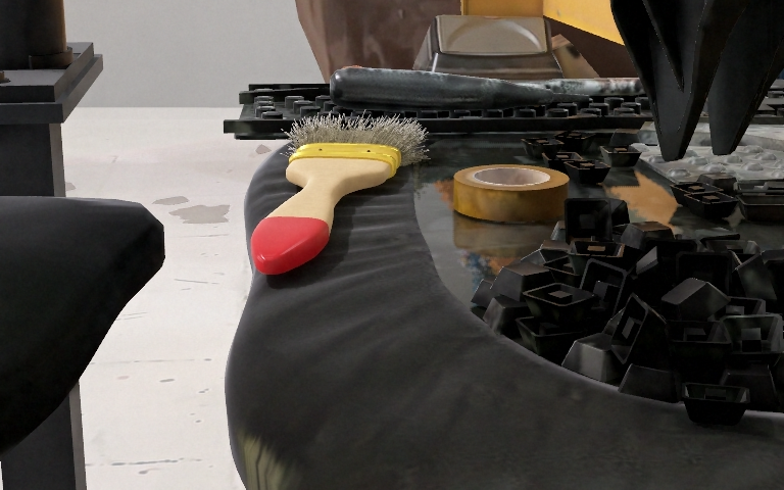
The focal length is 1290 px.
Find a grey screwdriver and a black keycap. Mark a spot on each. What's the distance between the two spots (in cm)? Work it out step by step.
Grey screwdriver: at (460, 89), depth ≈ 75.0 cm
Black keycap: at (700, 204), depth ≈ 55.7 cm
Offset across the image ≈ 11.8 cm
Depth offset = 75.0 - 55.7 = 19.3 cm
Distance = sqrt(offset across the image^2 + depth offset^2) = sqrt(11.8^2 + 19.3^2) = 22.6 cm
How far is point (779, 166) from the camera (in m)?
0.643
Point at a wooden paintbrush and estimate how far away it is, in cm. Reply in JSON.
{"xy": [326, 158], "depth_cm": 62.3}
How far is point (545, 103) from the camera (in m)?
0.762
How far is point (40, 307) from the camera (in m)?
0.593
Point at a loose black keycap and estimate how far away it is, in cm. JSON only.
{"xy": [571, 140], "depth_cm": 69.3}
